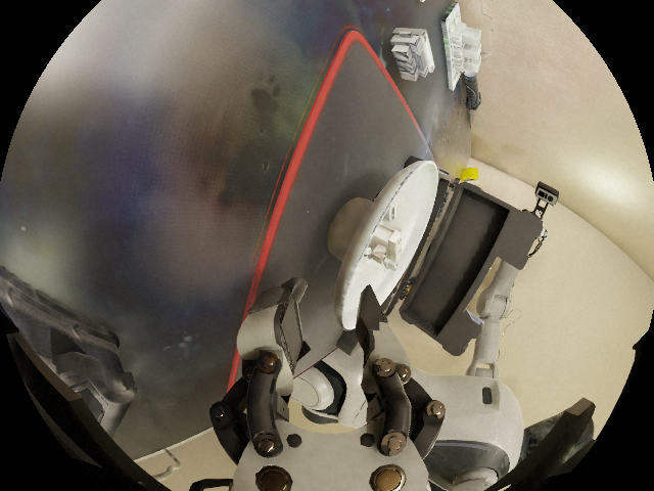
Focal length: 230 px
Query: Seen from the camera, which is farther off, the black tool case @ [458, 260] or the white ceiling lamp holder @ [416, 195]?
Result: The black tool case.
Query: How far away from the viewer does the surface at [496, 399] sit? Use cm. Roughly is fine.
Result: 33 cm.
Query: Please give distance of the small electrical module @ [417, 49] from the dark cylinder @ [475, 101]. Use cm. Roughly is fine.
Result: 36 cm.
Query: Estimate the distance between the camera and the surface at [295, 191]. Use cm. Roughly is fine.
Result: 13 cm.
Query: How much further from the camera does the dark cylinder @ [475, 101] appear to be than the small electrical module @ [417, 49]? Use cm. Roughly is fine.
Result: 22 cm.
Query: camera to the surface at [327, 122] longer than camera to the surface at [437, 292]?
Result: No.
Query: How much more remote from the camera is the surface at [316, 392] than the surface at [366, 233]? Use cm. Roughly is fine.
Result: 35 cm.
